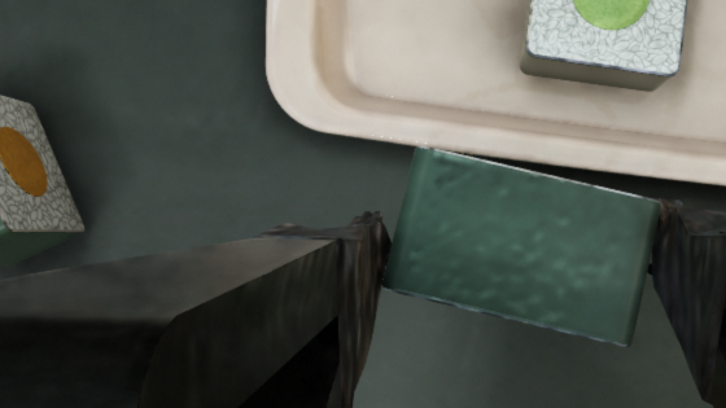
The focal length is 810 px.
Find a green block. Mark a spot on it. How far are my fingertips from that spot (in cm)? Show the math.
Where the fingertips would meet: pixel (520, 224), depth ≈ 12.7 cm
Green block: pixel (573, 246), depth ≈ 11.5 cm
Ahead = object depth − fingertip depth = 11.5 − 12.7 = -1.2 cm
Right of the fingertips ≈ 0.7 cm
Down from the fingertips ≈ 0.2 cm
Total distance = √(ahead² + right² + down²) = √((-1.2)² + 0.7² + 0.2²) = 1.4 cm
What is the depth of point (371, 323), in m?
0.11
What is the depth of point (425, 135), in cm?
20.2
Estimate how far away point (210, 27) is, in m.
0.22
